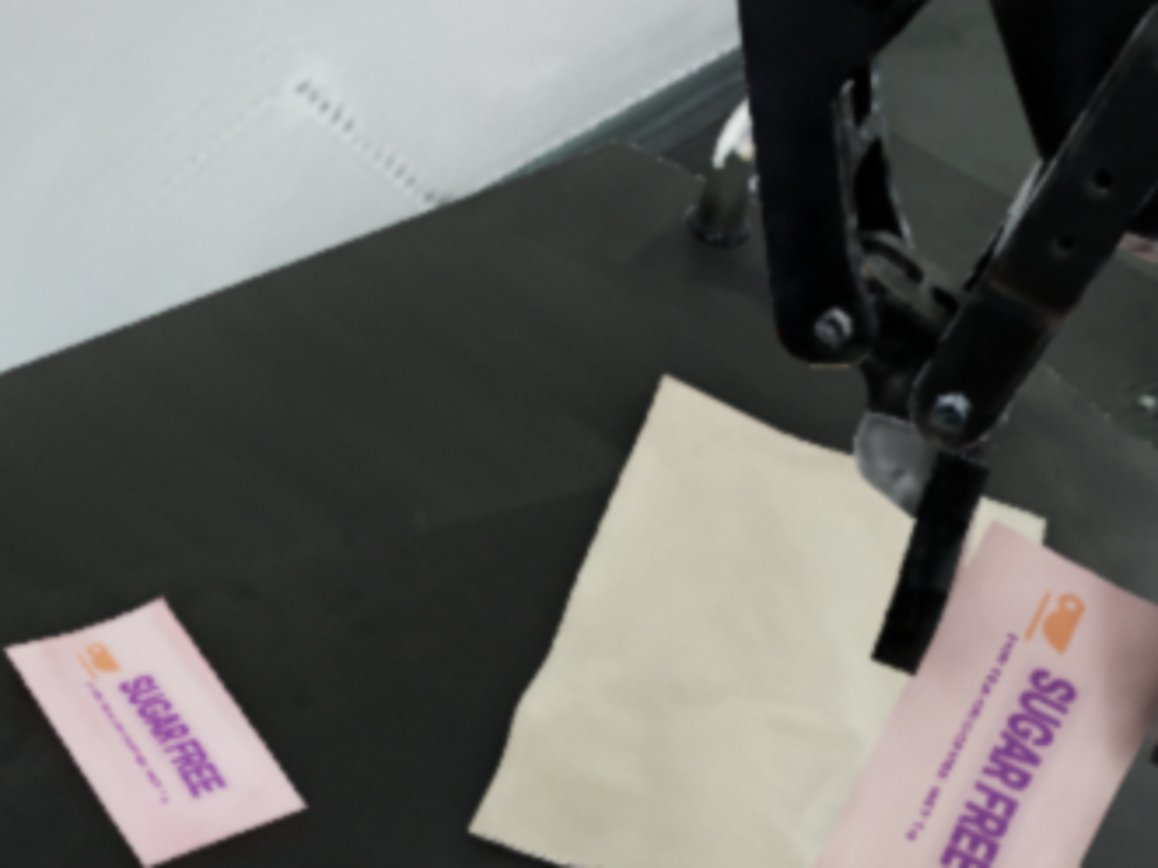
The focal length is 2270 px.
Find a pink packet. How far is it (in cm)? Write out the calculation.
Location: (1037, 775)
Edge pixels: (897, 700), (1108, 805)
Span in pixels = √((1108 − 897)² + (805 − 700)²) = 236 px
Actual span ≈ 3.4 cm
Depth = focal length × actual span ÷ span in pixels = 2270 × 3.4 ÷ 236 = 32.7 cm
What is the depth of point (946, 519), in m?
0.310
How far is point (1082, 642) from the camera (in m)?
0.338
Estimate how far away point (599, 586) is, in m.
0.527
